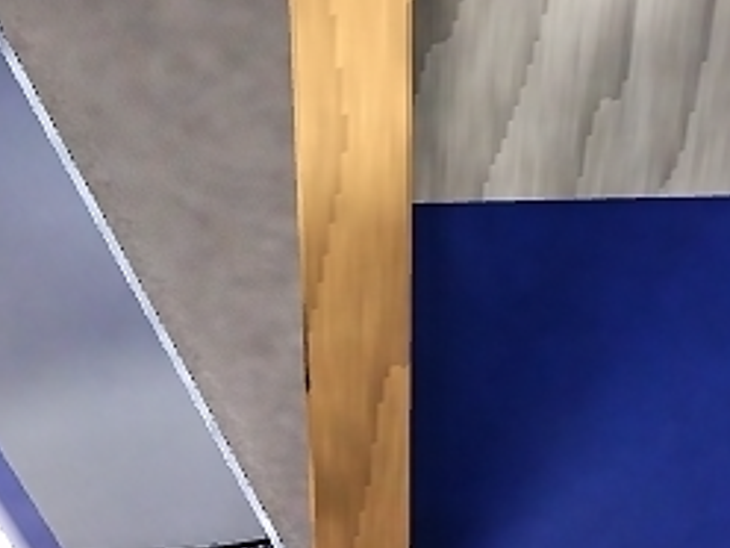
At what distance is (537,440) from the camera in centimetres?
13.1

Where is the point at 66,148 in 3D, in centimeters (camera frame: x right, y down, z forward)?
(-5.7, -2.4, 35.0)

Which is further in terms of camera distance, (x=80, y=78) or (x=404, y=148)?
(x=80, y=78)

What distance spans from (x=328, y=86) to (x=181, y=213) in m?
0.269

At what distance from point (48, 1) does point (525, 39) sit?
0.232m

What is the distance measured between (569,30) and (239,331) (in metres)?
0.269

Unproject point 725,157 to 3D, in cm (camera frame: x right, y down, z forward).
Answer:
(2.3, -0.7, 11.7)

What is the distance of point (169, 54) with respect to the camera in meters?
0.339

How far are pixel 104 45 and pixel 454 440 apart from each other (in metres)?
0.220

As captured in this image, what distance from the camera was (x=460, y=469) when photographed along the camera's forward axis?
132 millimetres

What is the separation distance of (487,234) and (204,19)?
0.222 metres

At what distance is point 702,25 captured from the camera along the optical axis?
0.366 feet

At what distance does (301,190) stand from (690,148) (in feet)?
0.103

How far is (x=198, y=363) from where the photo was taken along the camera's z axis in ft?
1.252

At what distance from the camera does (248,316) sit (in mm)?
375

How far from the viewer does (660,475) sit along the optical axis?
0.133m

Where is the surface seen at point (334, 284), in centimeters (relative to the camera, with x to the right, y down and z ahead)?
(-0.2, 0.1, 10.0)

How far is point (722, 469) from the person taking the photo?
13.3cm

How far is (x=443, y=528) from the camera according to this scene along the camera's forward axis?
0.136 m

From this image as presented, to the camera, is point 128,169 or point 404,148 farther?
point 128,169
